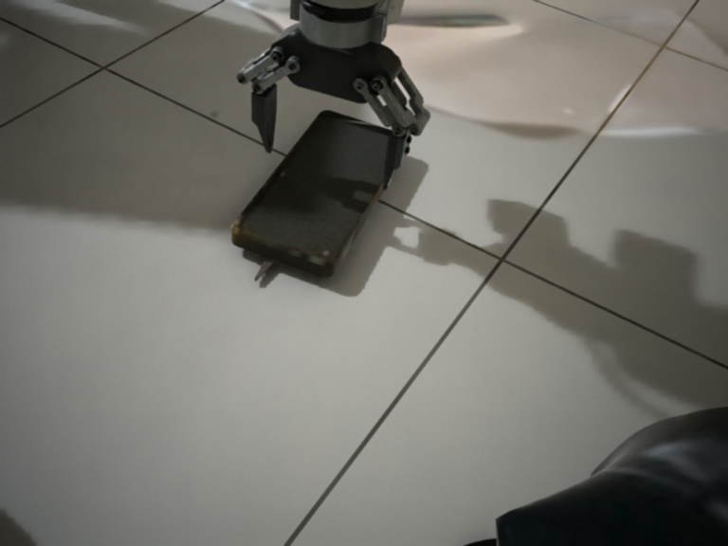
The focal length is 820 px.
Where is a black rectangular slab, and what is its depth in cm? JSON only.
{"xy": [312, 184], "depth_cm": 66.6}
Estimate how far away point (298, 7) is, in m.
0.563
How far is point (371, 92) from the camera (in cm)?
57.8
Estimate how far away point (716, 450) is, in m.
0.336
